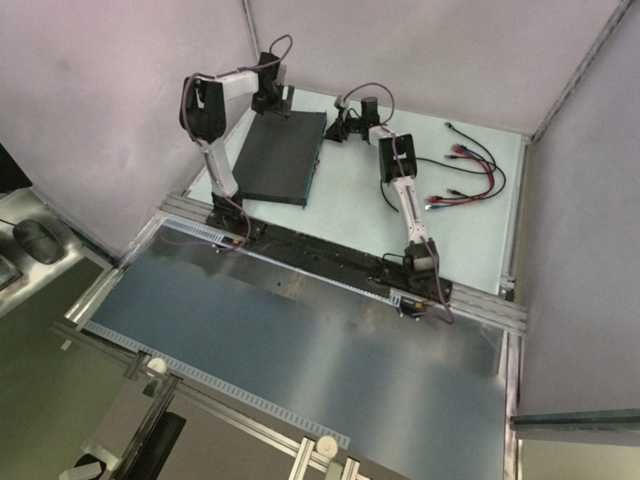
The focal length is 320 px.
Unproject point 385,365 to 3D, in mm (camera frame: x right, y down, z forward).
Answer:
(175, 333, 860)

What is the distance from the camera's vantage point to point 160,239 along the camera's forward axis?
3.619 feet

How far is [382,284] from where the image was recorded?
3.189ft

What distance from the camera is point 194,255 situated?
106.3 cm

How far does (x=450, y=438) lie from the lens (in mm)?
771

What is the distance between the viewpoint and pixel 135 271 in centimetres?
104.6

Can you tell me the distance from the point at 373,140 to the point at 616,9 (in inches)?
28.62

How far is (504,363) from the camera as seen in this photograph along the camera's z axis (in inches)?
33.30

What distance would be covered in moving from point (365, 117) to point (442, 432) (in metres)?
0.955

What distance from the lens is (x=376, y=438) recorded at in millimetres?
779

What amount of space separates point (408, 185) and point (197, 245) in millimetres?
701

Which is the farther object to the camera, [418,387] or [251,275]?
[251,275]

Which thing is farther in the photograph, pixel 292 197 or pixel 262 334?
pixel 292 197

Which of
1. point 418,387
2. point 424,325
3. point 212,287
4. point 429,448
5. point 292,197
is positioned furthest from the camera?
point 292,197

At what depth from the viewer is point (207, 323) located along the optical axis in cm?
94.6

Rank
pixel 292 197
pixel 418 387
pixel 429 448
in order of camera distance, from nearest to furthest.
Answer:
1. pixel 429 448
2. pixel 418 387
3. pixel 292 197

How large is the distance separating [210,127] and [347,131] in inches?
22.55

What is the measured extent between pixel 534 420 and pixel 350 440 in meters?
0.406

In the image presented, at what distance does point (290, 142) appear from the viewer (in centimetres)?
124.4

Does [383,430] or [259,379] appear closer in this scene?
[383,430]

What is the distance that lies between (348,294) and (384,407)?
30.8cm

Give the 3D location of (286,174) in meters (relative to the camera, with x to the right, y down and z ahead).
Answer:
(-0.120, -0.236, 1.162)

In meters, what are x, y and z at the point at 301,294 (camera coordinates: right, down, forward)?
(-0.055, 0.164, 0.973)
